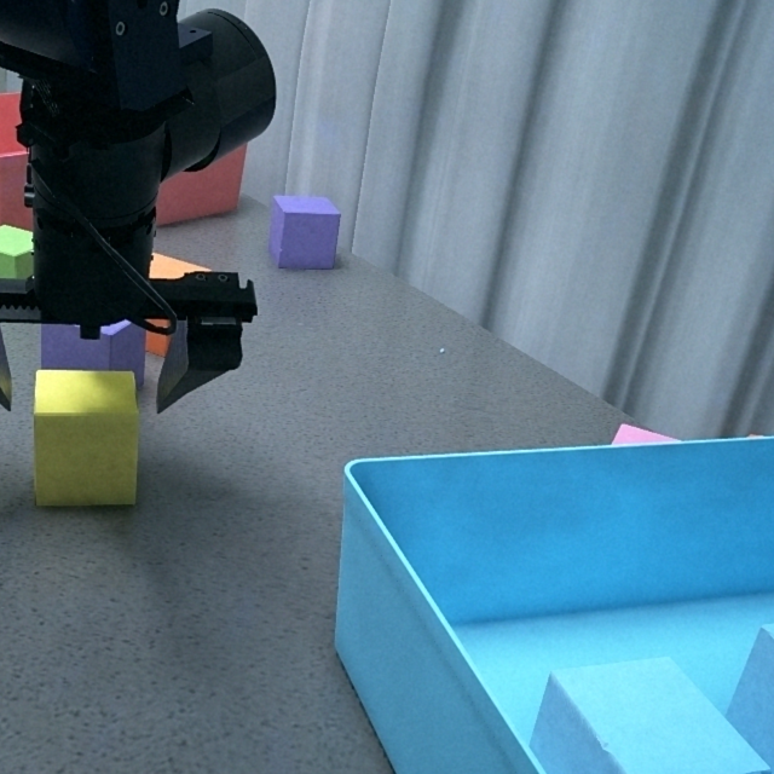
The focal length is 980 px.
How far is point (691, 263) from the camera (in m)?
0.694
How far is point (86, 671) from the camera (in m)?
0.438
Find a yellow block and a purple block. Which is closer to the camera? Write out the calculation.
Yellow block: pixel (90, 452), depth: about 54.1 cm
Purple block: pixel (306, 221), depth: about 94.0 cm
Compare the depths: 54.1 < 94.0
Closer: yellow block
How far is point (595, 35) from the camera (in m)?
0.736
